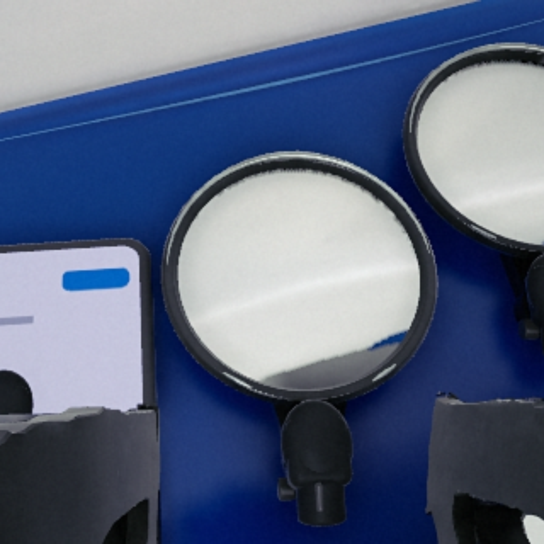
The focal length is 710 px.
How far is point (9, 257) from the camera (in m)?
0.212
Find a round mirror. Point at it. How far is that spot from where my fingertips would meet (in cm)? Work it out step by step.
Where the fingertips would meet: at (292, 452), depth ≈ 9.1 cm
Round mirror: at (301, 283), depth ≈ 20.5 cm
Ahead = object depth - fingertip depth = 20.5 - 9.1 = 11.4 cm
Right of the fingertips ≈ 1.2 cm
Down from the fingertips ≈ -2.0 cm
Distance = √(ahead² + right² + down²) = √(11.4² + 1.2² + (-2.0)²) = 11.6 cm
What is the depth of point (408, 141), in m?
0.224
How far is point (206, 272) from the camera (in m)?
0.207
